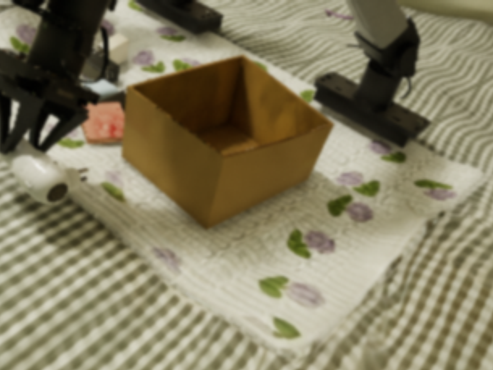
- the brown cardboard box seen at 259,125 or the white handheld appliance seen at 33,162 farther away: The brown cardboard box.
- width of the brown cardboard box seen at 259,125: 23.8cm.
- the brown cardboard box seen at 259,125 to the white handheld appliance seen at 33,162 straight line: 38.7cm.
